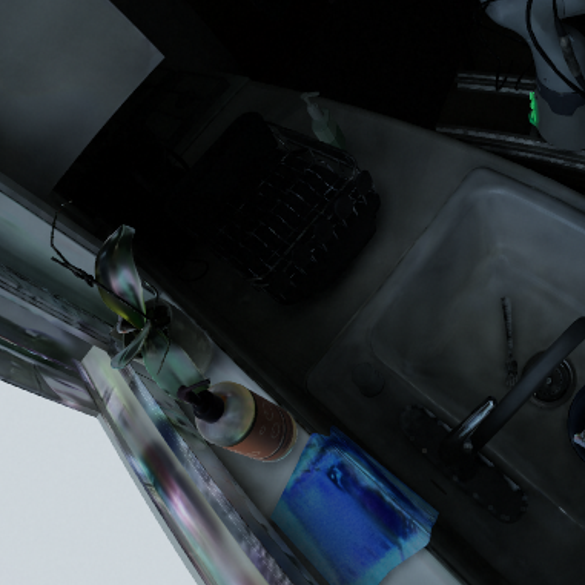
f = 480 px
In this image, which is closer: pixel (x=128, y=51) or the dish rack at (x=283, y=198)?
Answer: Pixel (x=128, y=51) sits closer.
Which one is closer to the lens, the soap bottle at (x=243, y=409) or pixel (x=138, y=226), in this image?
Answer: Looks like the soap bottle at (x=243, y=409).
depth of the flat blue rectangle at (x=376, y=522)
Answer: Around 45.1 cm.
Looking at this photo, what's the depth of pixel (x=392, y=126)?
Answer: Pixel (x=392, y=126) sits about 106.2 cm away.
Tell which is farther away: the potted plant at (x=180, y=353) or pixel (x=263, y=321).
Answer: Pixel (x=263, y=321) sits farther back.
